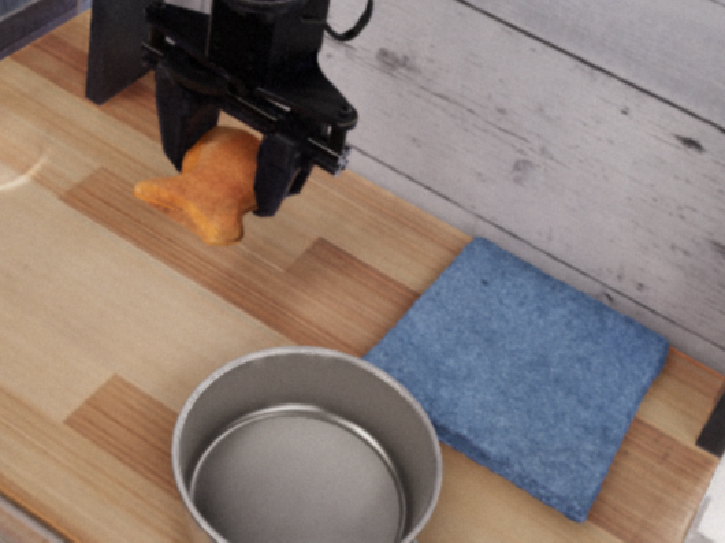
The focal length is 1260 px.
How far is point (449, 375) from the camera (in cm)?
53.2
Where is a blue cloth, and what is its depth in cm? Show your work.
Pixel: (495, 313)
Opposite edges: (413, 306), (625, 433)
Size in the image = √((625 - 413)² + (433 - 306)²) = 247 px
Actual size ≈ 10.6 cm
Depth = focal length × actual size / size in the image = 1260 × 10.6 / 247 = 54.1 cm
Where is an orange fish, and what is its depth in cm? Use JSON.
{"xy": [220, 164], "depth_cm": 52.3}
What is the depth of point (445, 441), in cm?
51.3
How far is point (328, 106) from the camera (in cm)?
48.9
